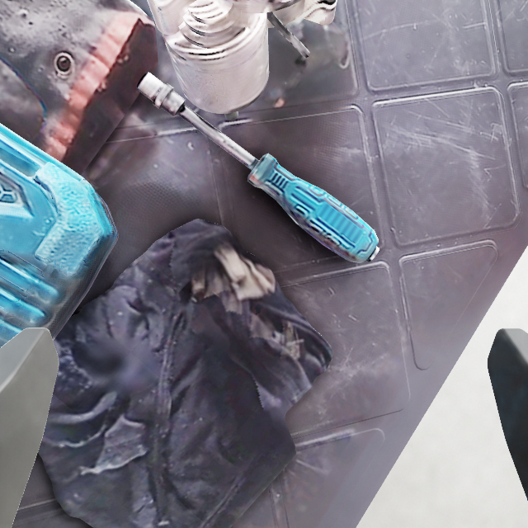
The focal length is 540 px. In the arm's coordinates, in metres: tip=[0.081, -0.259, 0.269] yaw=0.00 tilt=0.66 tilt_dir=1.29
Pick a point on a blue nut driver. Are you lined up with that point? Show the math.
Blue nut driver: at (314, 204)
Spot straight below the gripper: (189, 291)
Offset right in the picture ≈ 0.071 m
Offset up in the picture ≈ 0.050 m
Picture right, in the arm's axes = (cos(yaw), sin(yaw)) = (cos(0.00), sin(0.00)) = (1.000, 0.000)
Picture up, in the arm's axes = (-sin(yaw), cos(yaw)) = (0.000, 1.000)
Move = offset right * picture right + offset up * picture up = 0.071 * (1.000, 0.000) + 0.050 * (0.000, 1.000) = (0.071, 0.050) m
New position = tip + move = (0.081, -0.259) + (0.071, 0.050) = (0.152, -0.209) m
Length of the move = sqrt(0.071^2 + 0.050^2) = 0.087 m
Lined up (within 0.02 m)? 0.087 >= 0.02, so no
